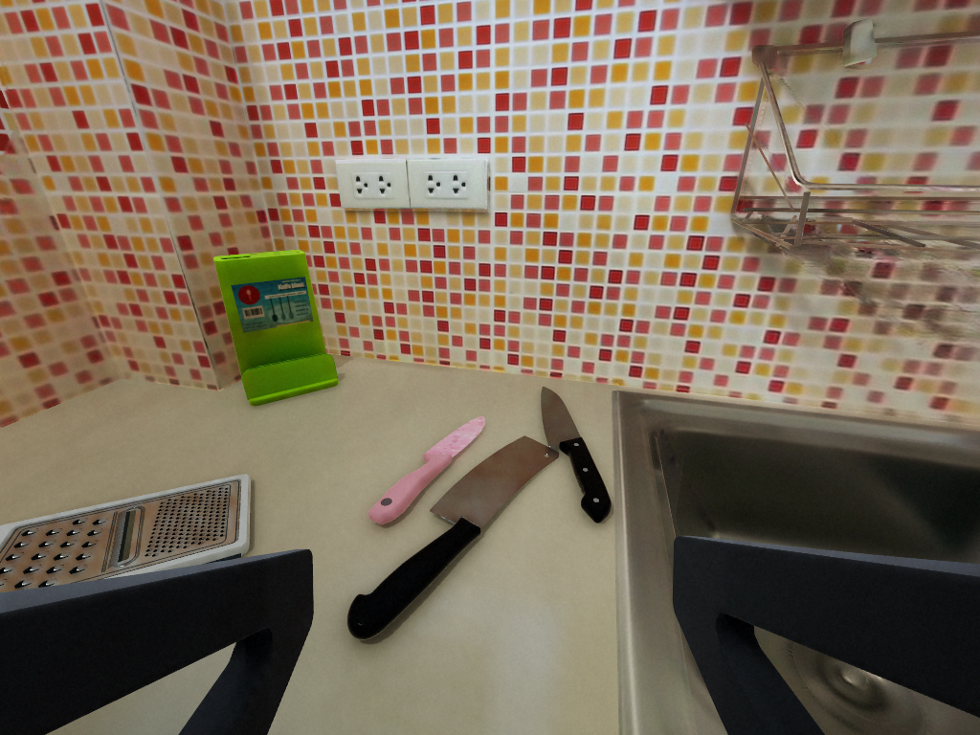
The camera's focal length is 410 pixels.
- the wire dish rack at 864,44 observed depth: 43.5 centimetres
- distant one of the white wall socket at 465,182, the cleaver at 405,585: The white wall socket
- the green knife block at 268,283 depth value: 61.2 centimetres
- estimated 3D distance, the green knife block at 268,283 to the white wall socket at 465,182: 32.8 centimetres
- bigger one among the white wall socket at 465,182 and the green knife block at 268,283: The green knife block
